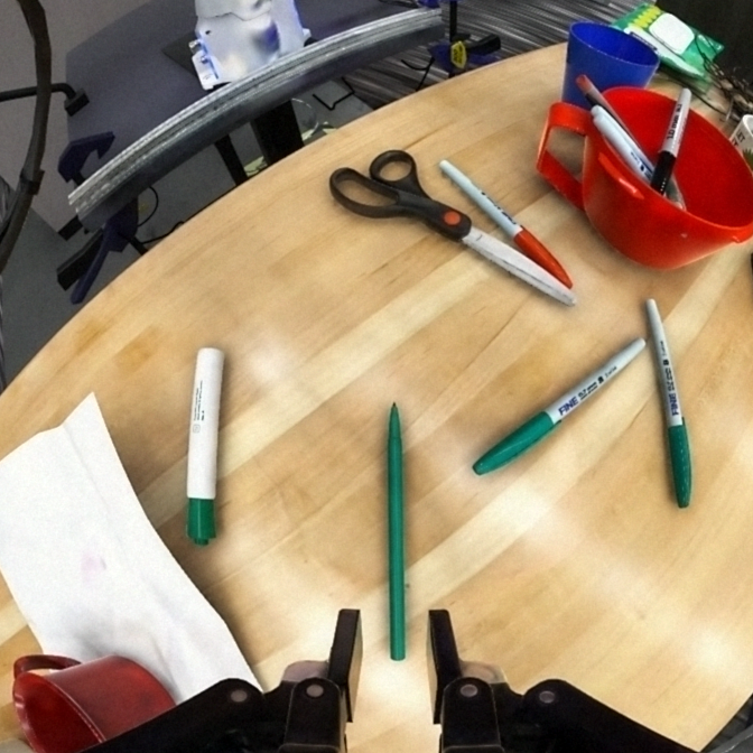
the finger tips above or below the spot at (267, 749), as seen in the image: above
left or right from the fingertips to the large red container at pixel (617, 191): right
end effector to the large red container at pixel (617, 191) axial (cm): 8
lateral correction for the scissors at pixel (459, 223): right
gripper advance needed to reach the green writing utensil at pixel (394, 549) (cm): 8
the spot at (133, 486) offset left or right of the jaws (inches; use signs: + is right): -7
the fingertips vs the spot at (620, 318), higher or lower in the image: lower
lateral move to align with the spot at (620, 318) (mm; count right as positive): 152
